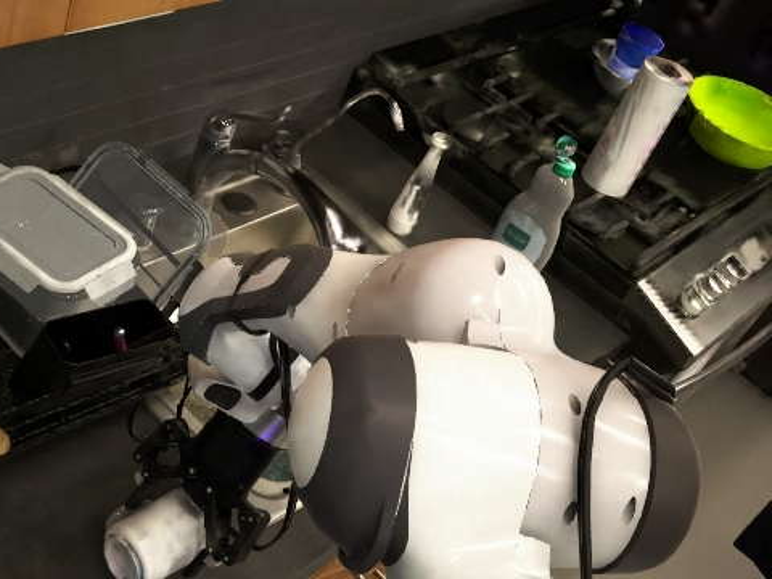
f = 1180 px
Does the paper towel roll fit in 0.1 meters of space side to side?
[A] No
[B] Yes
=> [B] Yes
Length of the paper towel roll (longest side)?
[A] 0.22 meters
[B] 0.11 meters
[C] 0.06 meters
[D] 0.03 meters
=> [A] 0.22 meters
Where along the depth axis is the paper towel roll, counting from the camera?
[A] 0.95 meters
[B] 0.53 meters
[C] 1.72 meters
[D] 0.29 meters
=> [C] 1.72 meters
